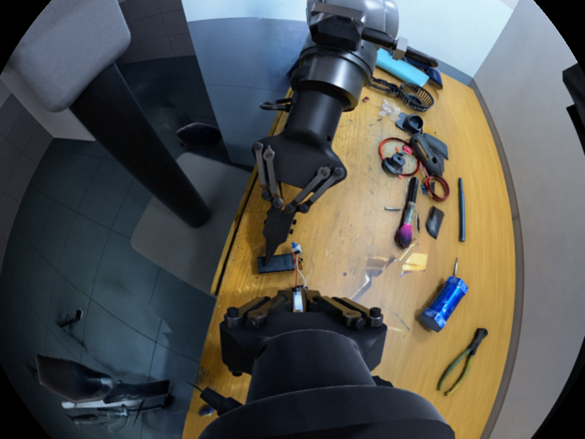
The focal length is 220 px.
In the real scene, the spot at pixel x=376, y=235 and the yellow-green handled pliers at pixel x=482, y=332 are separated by 0.231 m, point to point.
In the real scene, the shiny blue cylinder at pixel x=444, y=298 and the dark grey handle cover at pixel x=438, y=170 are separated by 0.199 m, point to point.
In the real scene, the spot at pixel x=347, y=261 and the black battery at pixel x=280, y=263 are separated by 0.084 m, point to point.
